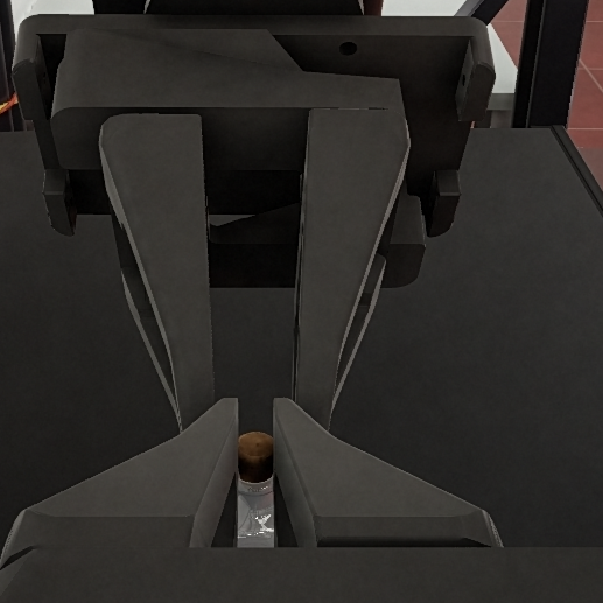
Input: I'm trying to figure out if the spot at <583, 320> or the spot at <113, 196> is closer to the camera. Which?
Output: spot at <113, 196>
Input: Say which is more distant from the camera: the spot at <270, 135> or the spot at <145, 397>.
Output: spot at <145, 397>
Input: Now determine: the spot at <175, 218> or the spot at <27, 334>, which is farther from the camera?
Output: spot at <27, 334>
